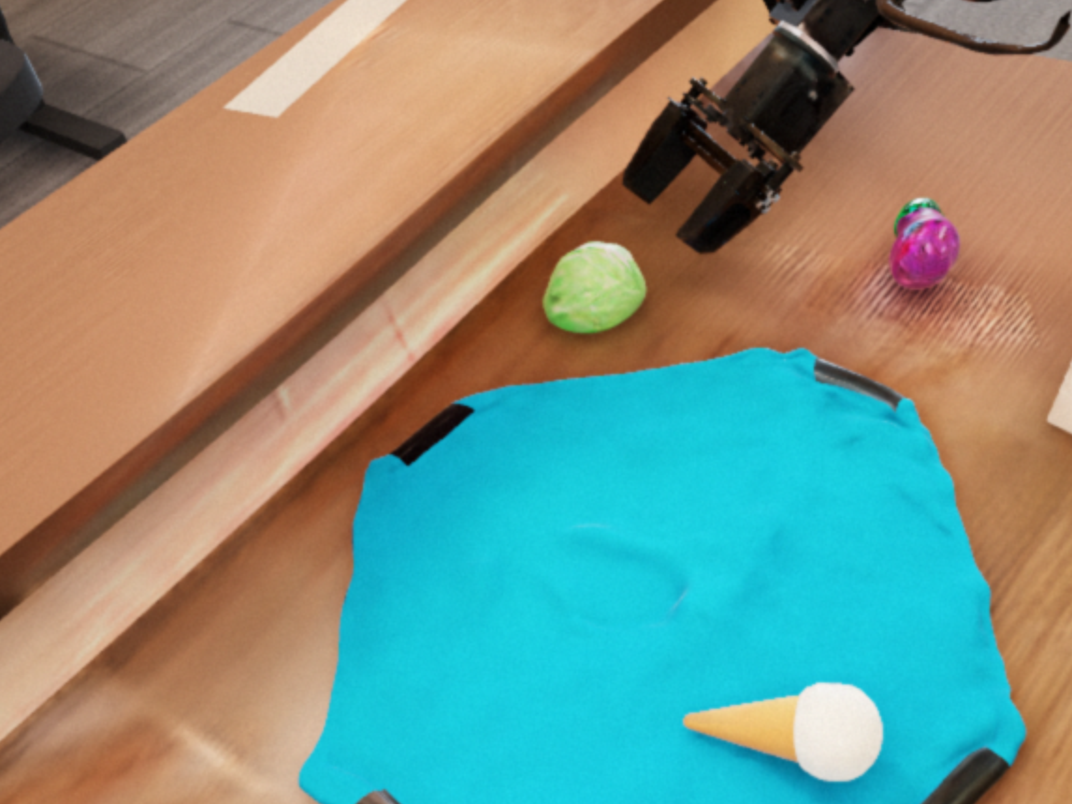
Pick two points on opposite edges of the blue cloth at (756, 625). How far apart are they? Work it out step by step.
Actual size ≈ 29.2 cm
Opposite edges: (338, 645), (989, 614)
Size in the image = √((989 - 338)² + (645 - 614)²) = 652 px
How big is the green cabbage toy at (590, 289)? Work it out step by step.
Actual size ≈ 5.9 cm
Opposite edges: (546, 312), (637, 266)
Size in the image = √((637 - 546)² + (312 - 266)²) = 102 px
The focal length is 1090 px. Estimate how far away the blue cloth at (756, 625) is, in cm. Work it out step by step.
Distance = focal length · actual size / size in the image = 1090 · 29.2 / 652 = 48.8 cm
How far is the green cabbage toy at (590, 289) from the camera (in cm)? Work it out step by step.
Distance = focal length · actual size / size in the image = 1090 · 5.9 / 102 = 63.0 cm
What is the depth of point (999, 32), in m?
2.054
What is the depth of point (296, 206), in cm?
54.3
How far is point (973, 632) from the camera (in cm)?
46.3
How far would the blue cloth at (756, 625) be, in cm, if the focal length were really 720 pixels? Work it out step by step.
Distance = focal length · actual size / size in the image = 720 · 29.2 / 652 = 32.2 cm
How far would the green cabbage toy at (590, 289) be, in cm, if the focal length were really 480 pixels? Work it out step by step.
Distance = focal length · actual size / size in the image = 480 · 5.9 / 102 = 27.8 cm
